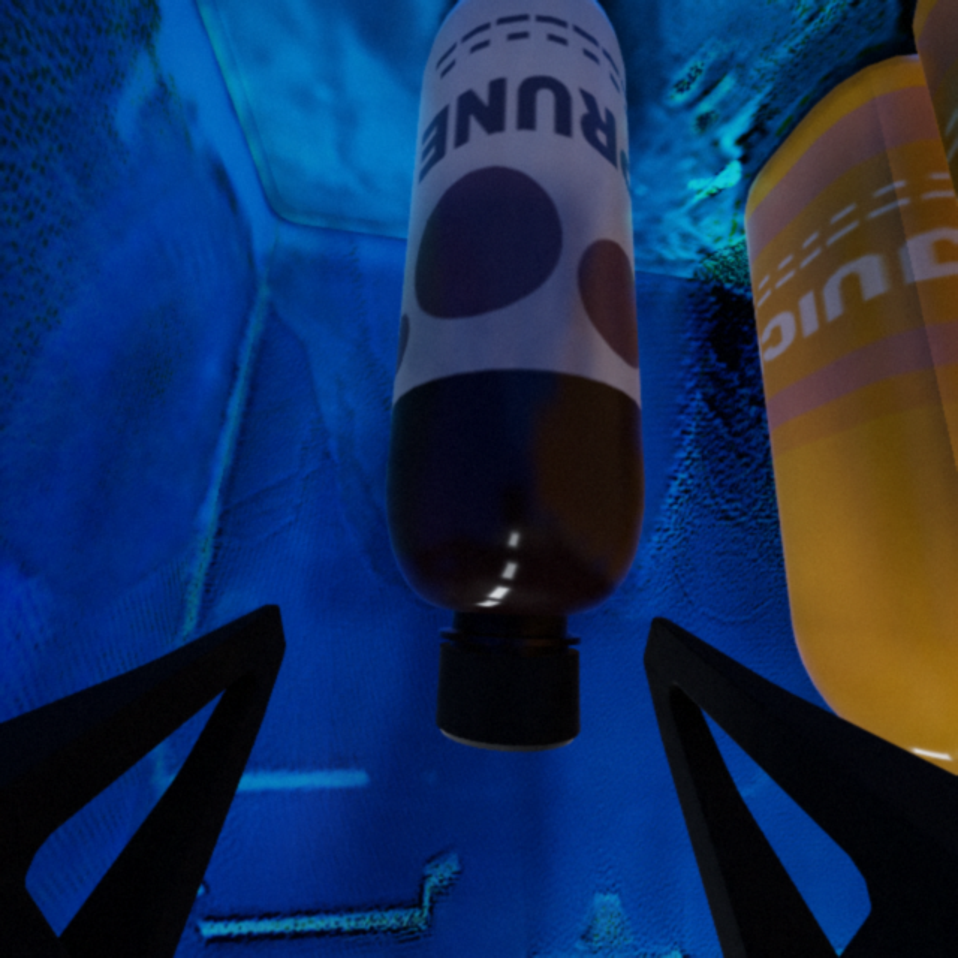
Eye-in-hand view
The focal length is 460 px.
How long is a straight line from the fingertips to the spot at pixel (244,51)?
19.1 cm away.
Which ways, and how much each, should the gripper shift so its fingertips land on the prune juice bottle at (499,348)?
0.7 cm right, 6.6 cm up and 0.9 cm forward to get there.
the spot at pixel (120,157) relative to the jaws, all three axes please
About 8.4 cm left, 10.6 cm up and 4.6 cm forward.
